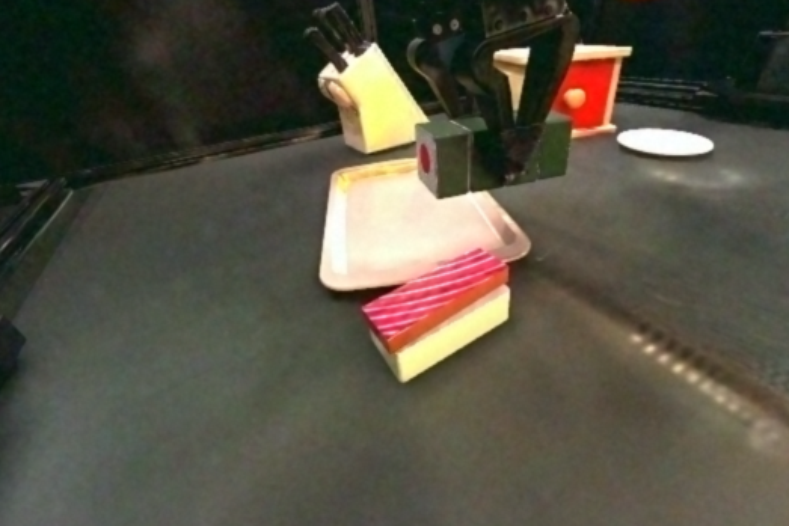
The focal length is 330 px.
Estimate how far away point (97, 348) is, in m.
0.189
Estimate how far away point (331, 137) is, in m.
0.554
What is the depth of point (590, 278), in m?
0.215
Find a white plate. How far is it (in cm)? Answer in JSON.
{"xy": [655, 145], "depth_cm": 41.6}
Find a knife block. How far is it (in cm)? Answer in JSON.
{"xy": [394, 124], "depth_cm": 45.8}
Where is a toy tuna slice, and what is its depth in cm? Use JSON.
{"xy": [459, 282], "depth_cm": 16.9}
